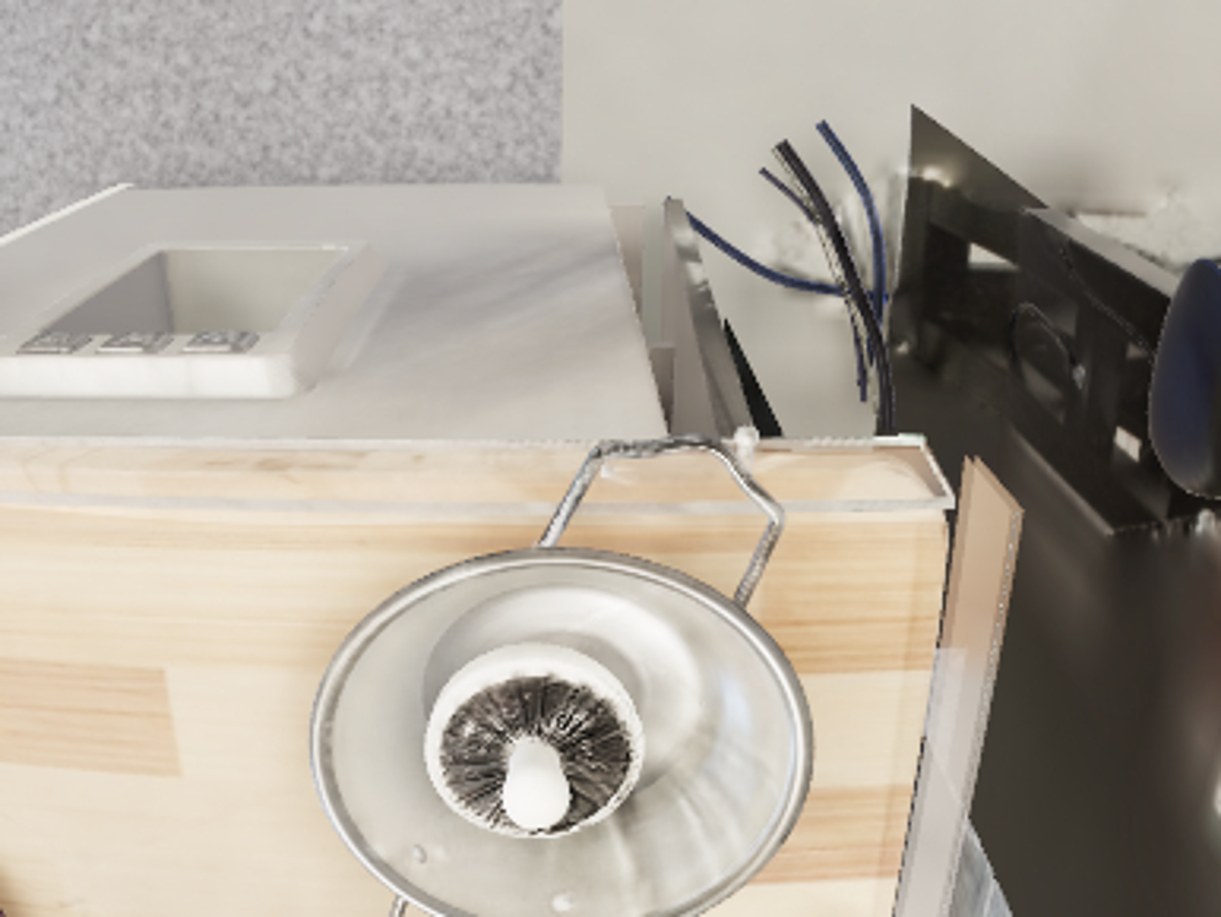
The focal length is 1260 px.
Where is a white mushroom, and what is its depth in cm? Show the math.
Pixel: (507, 732)
Endpoints: (427, 741), (644, 741)
Size in pixels = 644 - 427 = 217 px
Real size ≈ 4.5 cm
Distance from the camera = focal length × real size / size in pixels = 1260 × 4.5 / 217 = 26.1 cm
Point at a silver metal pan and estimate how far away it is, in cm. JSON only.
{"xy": [374, 760], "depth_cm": 26.3}
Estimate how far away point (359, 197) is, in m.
0.757
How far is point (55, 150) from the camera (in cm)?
83.1
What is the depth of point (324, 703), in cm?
24.1
